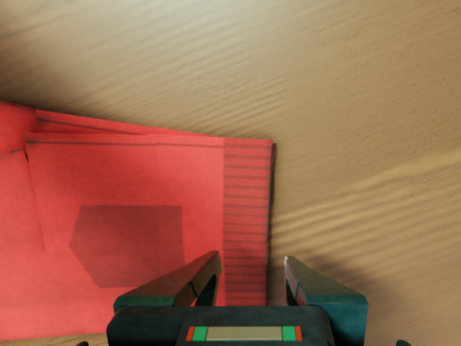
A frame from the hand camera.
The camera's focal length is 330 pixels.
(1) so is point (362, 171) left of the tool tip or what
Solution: no
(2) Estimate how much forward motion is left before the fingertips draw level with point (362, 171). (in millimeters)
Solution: 56 millimeters forward.
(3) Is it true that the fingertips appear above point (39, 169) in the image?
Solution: No.
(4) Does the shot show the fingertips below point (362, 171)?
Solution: Yes.
